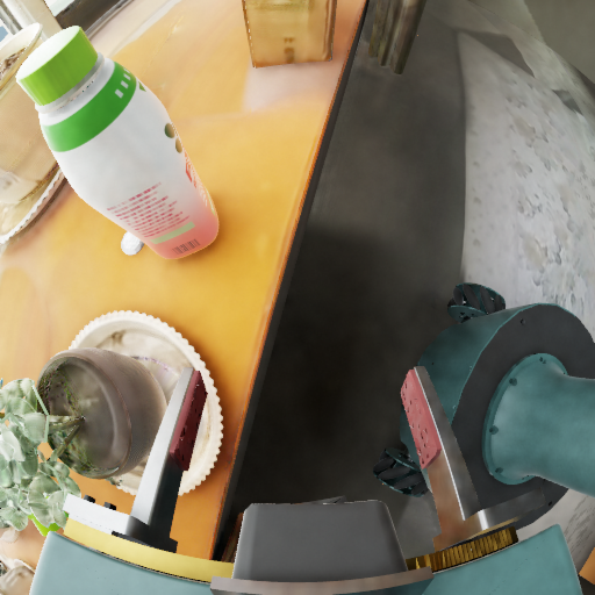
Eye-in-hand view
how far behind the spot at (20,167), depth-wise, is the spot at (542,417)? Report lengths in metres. 0.105
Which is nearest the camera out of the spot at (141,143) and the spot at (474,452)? spot at (141,143)
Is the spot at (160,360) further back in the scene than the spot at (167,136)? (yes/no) yes
